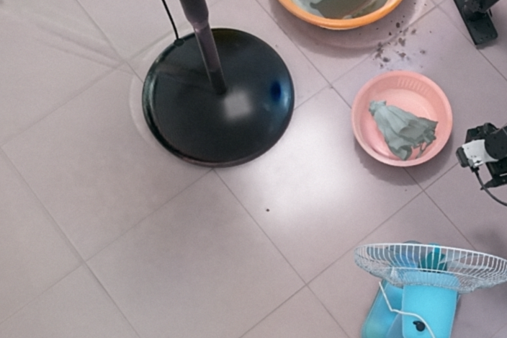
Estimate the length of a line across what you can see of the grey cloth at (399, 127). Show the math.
Real size ≈ 12.3 cm
Edge pixels: (390, 151), (406, 111)
Size in the image = √((406 − 390)² + (151 − 111)²) = 43 px
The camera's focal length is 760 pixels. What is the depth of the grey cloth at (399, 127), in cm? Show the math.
Distance = focal length × real size / size in the image = 760 × 12.3 / 43 = 217.4 cm
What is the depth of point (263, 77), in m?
2.081
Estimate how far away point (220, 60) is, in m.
2.083
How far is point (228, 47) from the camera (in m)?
2.101
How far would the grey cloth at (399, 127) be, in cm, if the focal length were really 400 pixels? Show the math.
Distance = focal length × real size / size in the image = 400 × 12.3 / 43 = 114.4 cm
